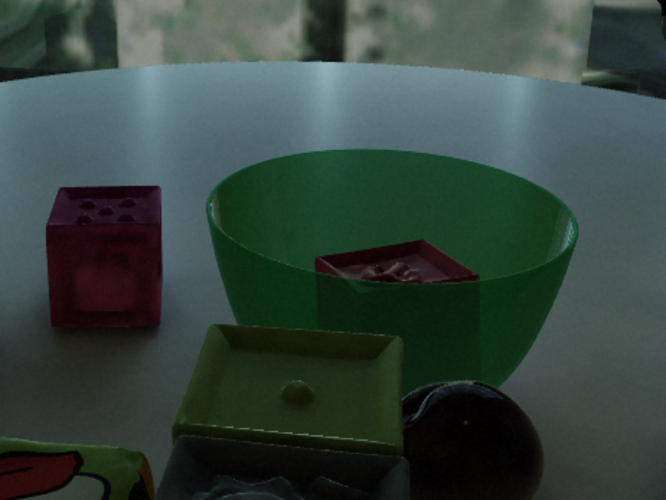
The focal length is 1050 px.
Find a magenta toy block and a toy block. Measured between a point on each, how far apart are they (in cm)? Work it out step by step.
Magenta toy block: pixel (120, 242), depth ≈ 50.7 cm
Toy block: pixel (283, 368), depth ≈ 27.8 cm
Offset in the image plane ≈ 6.2 cm
Depth offset = 50.7 - 27.8 = 22.9 cm
Straight-line distance = √(offset in the image plane² + depth offset²) = √(6.2² + 22.9²) = 23.7 cm
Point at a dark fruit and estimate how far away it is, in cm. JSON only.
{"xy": [498, 476], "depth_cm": 35.1}
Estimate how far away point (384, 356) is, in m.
0.279
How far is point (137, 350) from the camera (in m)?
0.498
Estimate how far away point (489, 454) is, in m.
0.351
